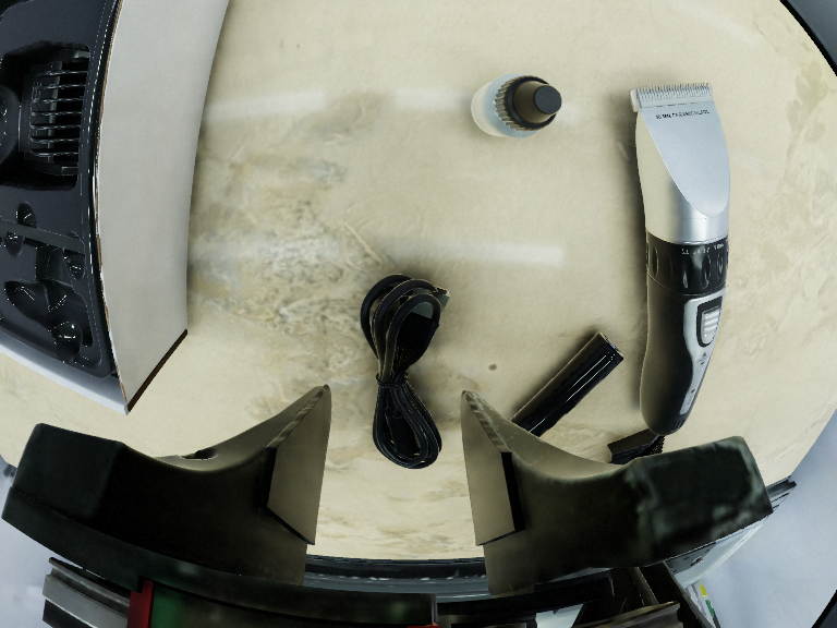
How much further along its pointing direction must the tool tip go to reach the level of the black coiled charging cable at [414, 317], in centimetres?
Approx. 2 cm.
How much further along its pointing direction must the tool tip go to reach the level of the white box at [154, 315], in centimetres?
Approx. 1 cm.
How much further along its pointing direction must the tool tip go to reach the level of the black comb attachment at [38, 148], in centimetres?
Approx. 2 cm.
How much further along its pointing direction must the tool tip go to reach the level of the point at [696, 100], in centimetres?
Approx. 4 cm.
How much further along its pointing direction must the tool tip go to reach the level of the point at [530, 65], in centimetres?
Approx. 6 cm.
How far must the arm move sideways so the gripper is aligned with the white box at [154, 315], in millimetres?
97 mm left.
